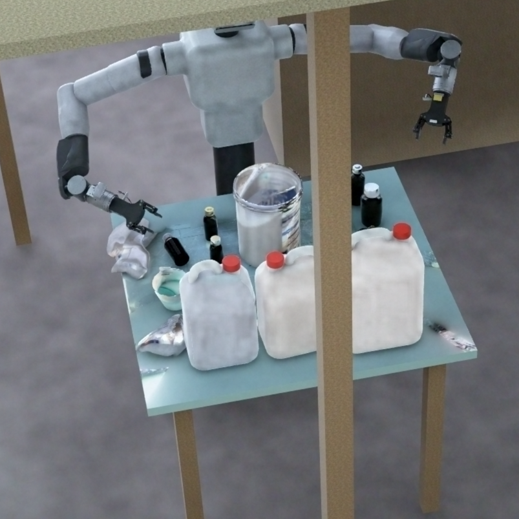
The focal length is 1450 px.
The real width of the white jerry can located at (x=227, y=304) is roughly 0.19m.
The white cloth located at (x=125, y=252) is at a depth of 4.31m.
